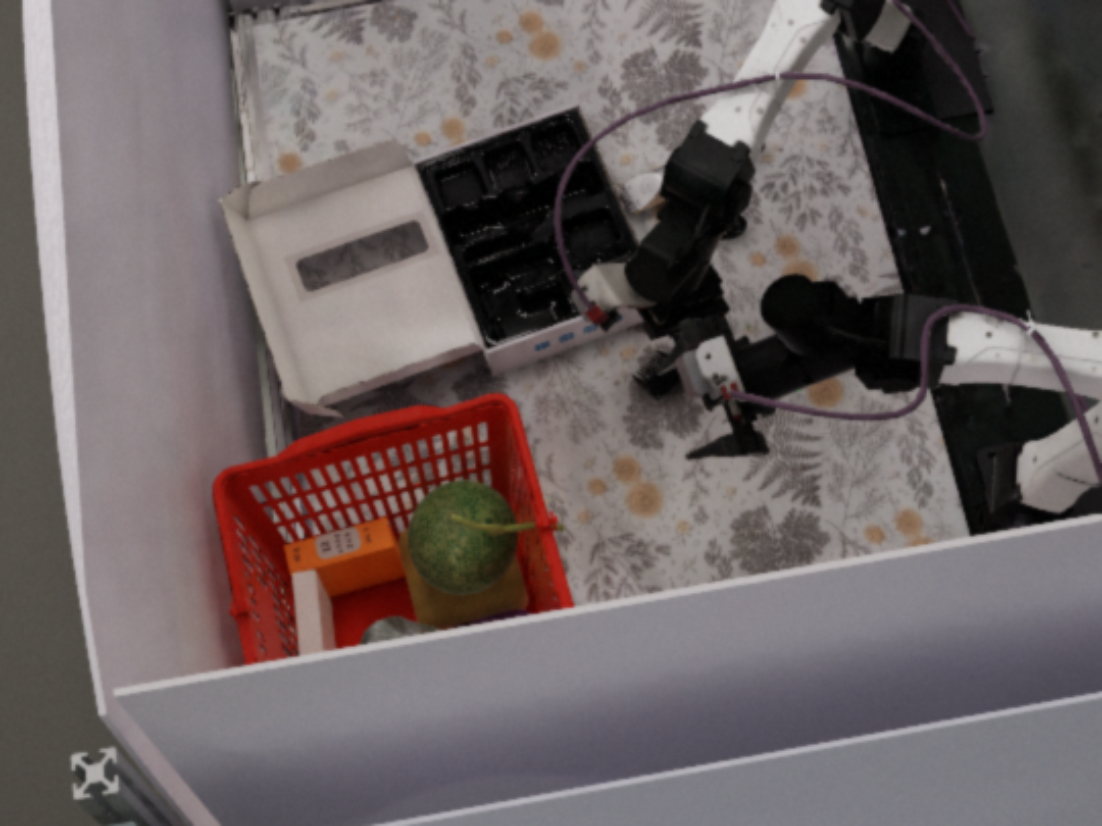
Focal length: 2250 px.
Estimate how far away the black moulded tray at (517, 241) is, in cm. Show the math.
Real span ≈ 24.1 cm
Opposite edges: (497, 137), (564, 322)
Span in pixels = √((564 − 497)² + (322 − 137)²) = 197 px
Distance = focal length × real span ÷ span in pixels = 2250 × 24.1 ÷ 197 = 275.3 cm
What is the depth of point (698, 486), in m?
2.477
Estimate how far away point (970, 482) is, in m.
2.445
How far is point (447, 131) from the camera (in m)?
2.740
